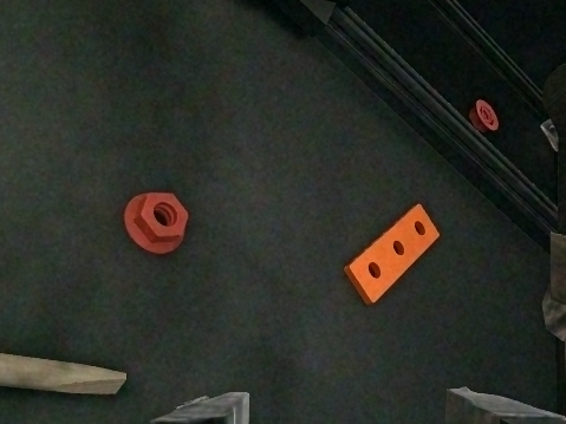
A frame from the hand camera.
The red nut located at 136,216 is at a depth of 306 mm.
From the viewpoint of this photo, the point at 174,70 is 374 mm away.
The camera sees the orange strip located at 394,267 at a depth of 418 mm.
